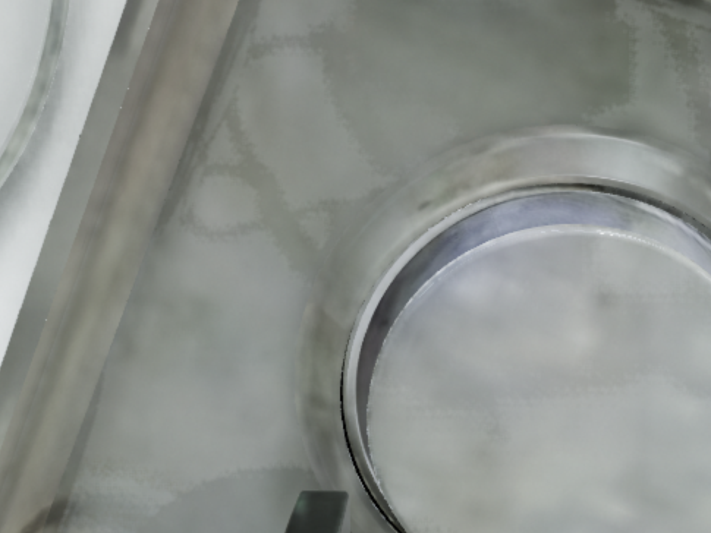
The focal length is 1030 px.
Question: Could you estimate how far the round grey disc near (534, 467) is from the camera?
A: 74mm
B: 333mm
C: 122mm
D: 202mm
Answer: D

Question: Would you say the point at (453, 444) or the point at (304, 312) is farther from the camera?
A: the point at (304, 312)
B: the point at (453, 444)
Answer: A

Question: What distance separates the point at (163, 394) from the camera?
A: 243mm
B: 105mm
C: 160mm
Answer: A

